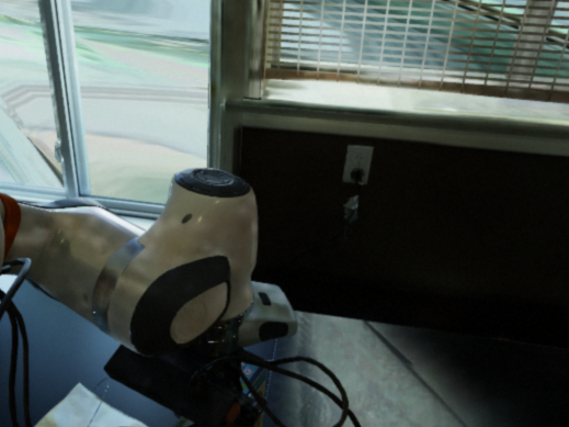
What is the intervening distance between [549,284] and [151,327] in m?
1.625

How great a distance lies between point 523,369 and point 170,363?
35.04 inches

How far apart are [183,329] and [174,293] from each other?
0.037 meters

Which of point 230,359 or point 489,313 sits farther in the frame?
point 489,313

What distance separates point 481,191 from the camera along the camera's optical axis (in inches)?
68.62

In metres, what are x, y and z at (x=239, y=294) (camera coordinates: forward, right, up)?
(0.589, -0.043, -0.077)

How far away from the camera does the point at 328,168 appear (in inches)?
68.94

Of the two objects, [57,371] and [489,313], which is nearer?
[57,371]

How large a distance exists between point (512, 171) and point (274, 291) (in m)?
1.202

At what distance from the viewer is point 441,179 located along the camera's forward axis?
1736 millimetres

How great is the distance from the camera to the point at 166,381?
57.4 centimetres

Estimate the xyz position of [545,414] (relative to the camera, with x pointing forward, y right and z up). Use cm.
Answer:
(116.9, 45.4, -35.7)

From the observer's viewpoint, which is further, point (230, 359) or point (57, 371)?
point (57, 371)

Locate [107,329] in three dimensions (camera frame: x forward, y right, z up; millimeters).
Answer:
(500, -146, -96)

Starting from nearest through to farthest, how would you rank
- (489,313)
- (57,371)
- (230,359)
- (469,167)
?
(230,359)
(57,371)
(469,167)
(489,313)

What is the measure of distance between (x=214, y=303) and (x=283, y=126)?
120.0cm

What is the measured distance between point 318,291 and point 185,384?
130.4cm

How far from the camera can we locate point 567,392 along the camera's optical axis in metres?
1.222

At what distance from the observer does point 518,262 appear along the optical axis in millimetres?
1845

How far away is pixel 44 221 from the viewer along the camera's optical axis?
0.506m

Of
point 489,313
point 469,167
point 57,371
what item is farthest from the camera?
point 489,313

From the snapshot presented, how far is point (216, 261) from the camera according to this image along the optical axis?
1.721 feet

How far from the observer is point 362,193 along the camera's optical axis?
1.781m
